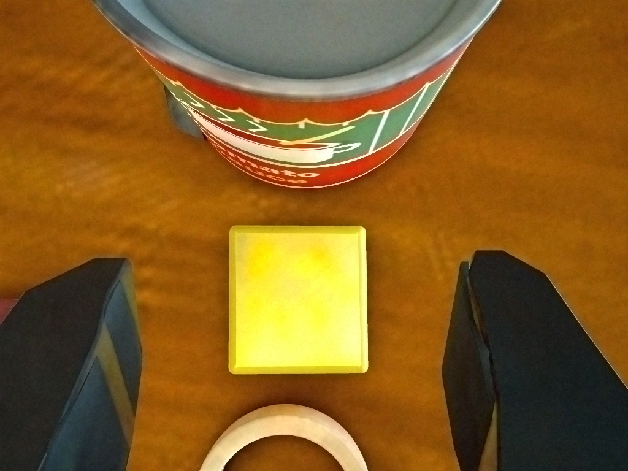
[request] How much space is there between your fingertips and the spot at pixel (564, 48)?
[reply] 116 mm.
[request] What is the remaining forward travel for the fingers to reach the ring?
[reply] 12 mm.
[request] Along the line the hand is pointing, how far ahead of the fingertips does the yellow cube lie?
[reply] 30 mm.
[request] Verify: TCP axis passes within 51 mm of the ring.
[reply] Nope.
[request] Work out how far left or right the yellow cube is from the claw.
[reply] 5 mm left.
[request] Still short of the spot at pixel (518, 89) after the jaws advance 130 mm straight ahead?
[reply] Nope.
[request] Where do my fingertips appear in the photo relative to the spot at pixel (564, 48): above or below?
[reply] Below.
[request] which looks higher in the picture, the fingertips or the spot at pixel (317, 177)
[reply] The spot at pixel (317, 177).
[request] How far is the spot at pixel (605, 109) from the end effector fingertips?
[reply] 114 mm.
